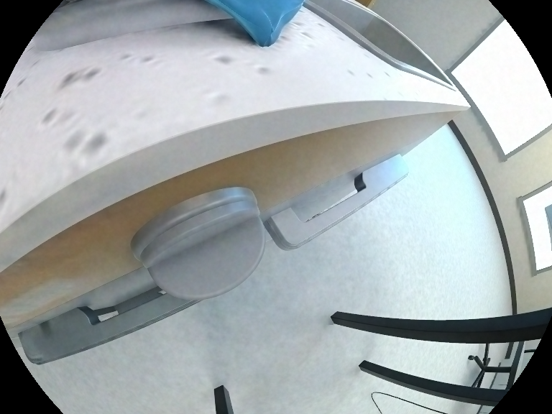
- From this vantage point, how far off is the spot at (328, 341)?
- 58.8 cm.
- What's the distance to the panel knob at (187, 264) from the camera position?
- 6.8 cm.
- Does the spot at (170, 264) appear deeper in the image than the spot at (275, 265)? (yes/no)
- No.
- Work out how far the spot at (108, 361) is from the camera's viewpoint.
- 34.7 cm.
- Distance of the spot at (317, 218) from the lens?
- 18.2 cm.
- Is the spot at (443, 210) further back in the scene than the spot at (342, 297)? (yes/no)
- Yes.
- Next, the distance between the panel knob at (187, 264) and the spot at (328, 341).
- 72.0 cm.
